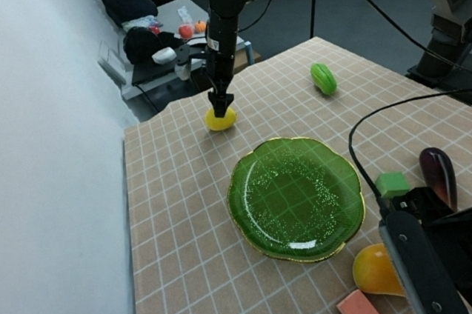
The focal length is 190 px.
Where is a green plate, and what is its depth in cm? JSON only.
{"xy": [287, 221], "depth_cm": 35.9}
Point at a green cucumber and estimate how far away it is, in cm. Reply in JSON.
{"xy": [327, 84], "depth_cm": 51.7}
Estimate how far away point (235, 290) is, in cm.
31.6
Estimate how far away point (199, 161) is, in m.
0.495
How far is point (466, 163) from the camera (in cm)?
36.1
